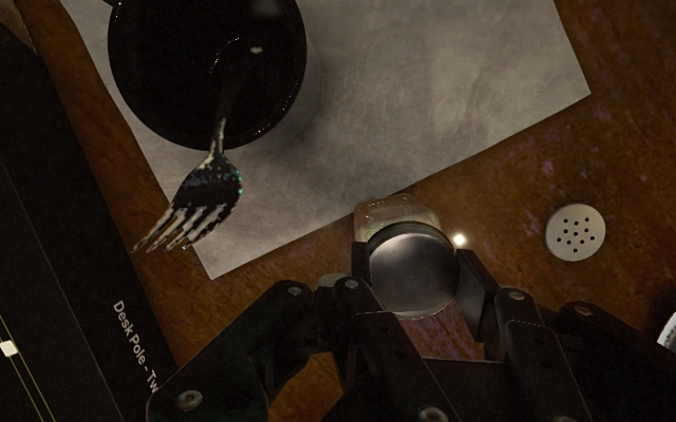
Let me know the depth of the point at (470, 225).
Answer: 262 millimetres
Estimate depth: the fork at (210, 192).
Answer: 144 millimetres
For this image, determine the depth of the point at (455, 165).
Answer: 256 millimetres
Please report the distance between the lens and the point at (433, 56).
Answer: 244 millimetres
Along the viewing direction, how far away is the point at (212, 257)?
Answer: 256 millimetres
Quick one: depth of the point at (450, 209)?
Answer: 261 millimetres
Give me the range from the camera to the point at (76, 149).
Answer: 257 millimetres
